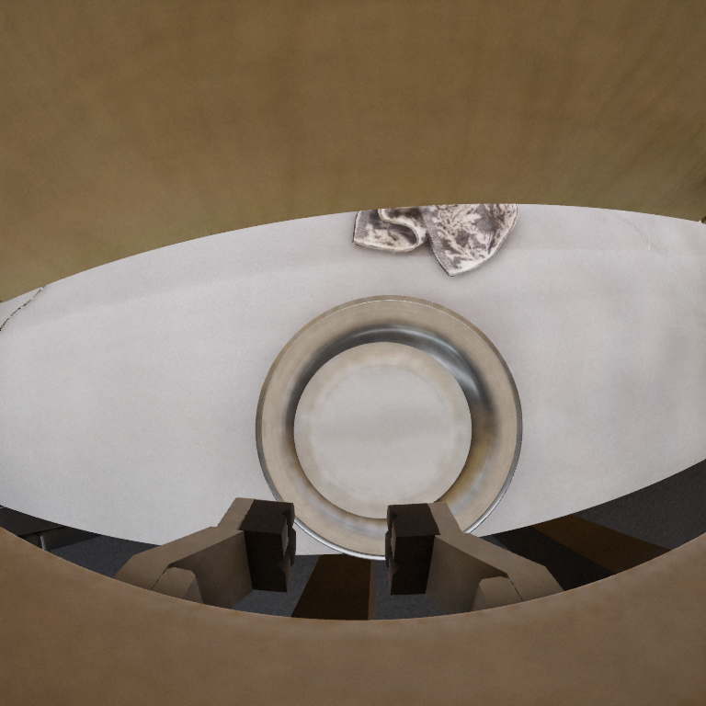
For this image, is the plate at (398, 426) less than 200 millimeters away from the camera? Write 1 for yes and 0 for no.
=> 0
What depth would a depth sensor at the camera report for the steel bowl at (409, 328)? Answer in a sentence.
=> The steel bowl at (409, 328) has a depth from the camera of 435 millimeters.
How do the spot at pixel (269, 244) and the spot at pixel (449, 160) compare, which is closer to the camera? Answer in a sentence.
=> Of the spot at pixel (269, 244) and the spot at pixel (449, 160), the camera is closer to the spot at pixel (449, 160).
